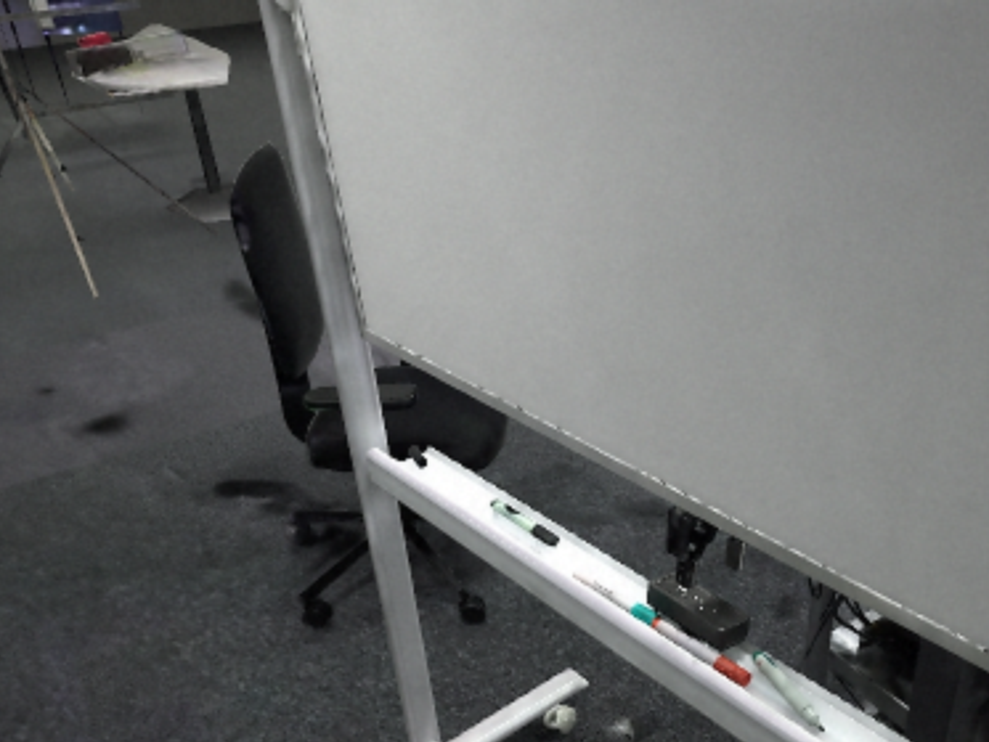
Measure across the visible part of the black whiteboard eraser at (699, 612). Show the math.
True size ≈ 13.4 cm
Edges: (649, 580), (744, 640)
Size in the image = √((744 - 649)² + (640 - 580)²) = 112 px
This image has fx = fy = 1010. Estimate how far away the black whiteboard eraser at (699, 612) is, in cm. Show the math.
Distance = focal length × true size / size in the image = 1010 × 13.4 / 112 = 120.8 cm
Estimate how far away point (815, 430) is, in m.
0.837
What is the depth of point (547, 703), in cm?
205.9
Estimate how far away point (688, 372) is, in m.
0.928
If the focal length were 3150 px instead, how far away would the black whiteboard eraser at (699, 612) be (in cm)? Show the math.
Distance = focal length × true size / size in the image = 3150 × 13.4 / 112 = 376.9 cm
